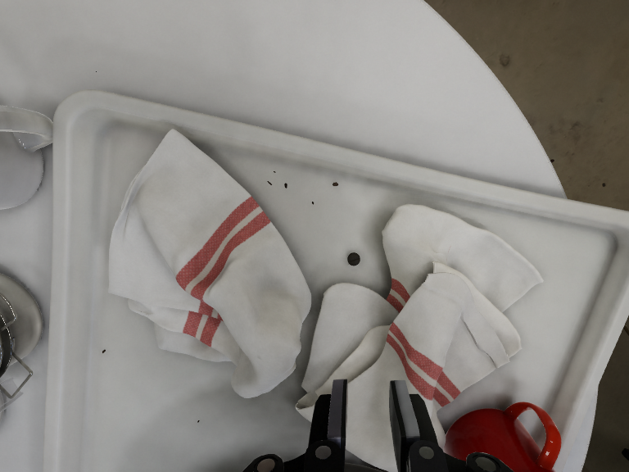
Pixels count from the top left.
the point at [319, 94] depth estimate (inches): 9.7
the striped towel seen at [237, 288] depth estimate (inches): 8.4
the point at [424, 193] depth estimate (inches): 9.7
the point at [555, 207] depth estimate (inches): 8.4
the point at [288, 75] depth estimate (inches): 9.7
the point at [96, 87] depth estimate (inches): 10.4
